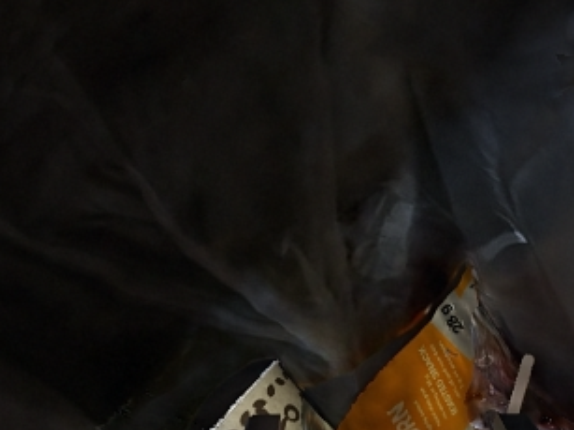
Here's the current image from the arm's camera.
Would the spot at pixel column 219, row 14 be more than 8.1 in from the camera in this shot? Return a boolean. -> true
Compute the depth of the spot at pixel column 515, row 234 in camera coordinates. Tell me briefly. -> Roughly 14.2 in from the viewpoint.
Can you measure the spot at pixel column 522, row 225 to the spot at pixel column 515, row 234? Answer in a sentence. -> I get 0.4 in.
